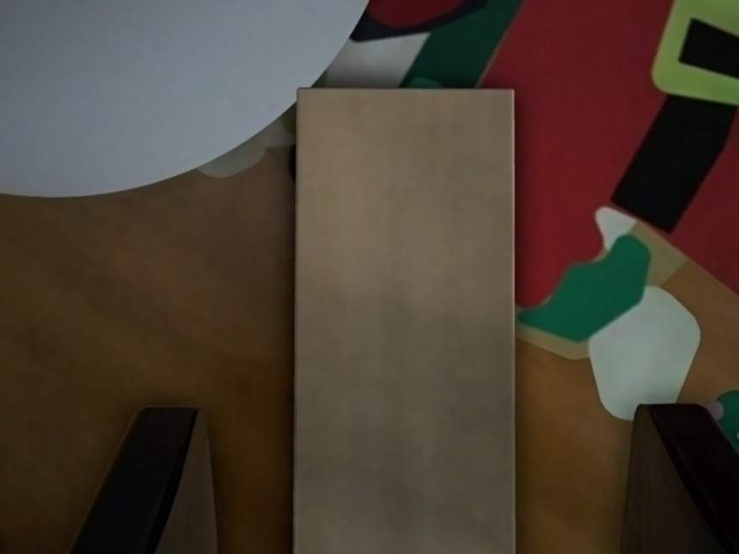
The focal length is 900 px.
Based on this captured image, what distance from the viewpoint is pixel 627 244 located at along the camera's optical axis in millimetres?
114

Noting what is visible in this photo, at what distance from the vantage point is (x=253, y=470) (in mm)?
113

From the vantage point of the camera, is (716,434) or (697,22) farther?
(697,22)

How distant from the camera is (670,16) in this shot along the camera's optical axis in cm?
11.6

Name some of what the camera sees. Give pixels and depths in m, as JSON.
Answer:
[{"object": "wooden block", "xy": [383, 279], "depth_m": 0.099}]

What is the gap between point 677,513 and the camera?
0.081 metres

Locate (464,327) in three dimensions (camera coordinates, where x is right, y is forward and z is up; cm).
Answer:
(1.0, 9.9, -0.6)

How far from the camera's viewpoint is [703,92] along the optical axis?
11.5cm

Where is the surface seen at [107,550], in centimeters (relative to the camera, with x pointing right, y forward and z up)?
(-2.0, 7.0, -2.1)

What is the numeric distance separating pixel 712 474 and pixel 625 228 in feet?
0.138

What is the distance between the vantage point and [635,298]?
0.114 meters

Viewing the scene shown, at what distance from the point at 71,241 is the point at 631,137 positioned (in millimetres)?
72

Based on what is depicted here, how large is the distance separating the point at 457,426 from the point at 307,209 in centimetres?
2.9

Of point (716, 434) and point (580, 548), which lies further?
point (580, 548)

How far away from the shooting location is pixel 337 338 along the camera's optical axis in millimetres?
99

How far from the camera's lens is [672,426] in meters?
0.087
